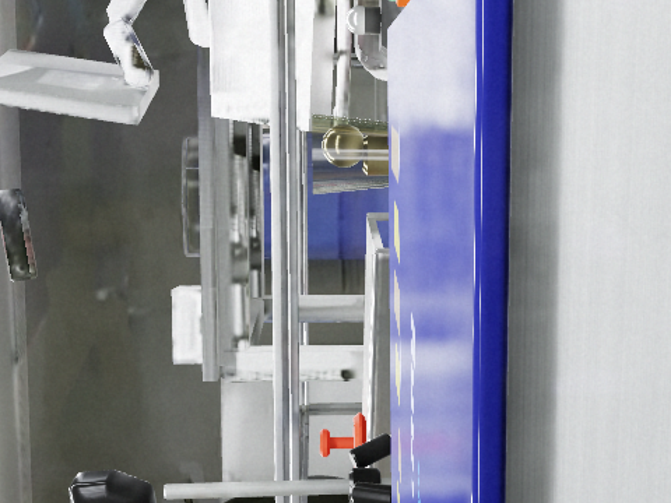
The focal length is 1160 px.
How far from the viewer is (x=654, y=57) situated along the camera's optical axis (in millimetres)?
106

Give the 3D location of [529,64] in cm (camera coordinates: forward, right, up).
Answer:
(10.7, 1.8, 1.7)

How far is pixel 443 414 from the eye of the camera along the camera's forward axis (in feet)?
0.47

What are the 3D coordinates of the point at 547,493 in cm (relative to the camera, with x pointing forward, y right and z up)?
(11.3, 2.1, -2.4)

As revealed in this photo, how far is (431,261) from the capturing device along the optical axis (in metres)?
0.17

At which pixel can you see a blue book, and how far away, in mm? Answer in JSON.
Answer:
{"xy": [558, 199], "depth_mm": 108}

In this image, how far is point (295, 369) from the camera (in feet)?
6.77

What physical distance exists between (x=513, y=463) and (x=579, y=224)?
0.02 metres

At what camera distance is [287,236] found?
2.06 meters

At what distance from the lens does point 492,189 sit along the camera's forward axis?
0.342ft

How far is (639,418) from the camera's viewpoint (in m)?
0.11

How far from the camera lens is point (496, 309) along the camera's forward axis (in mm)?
106

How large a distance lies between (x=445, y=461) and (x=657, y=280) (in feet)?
0.14
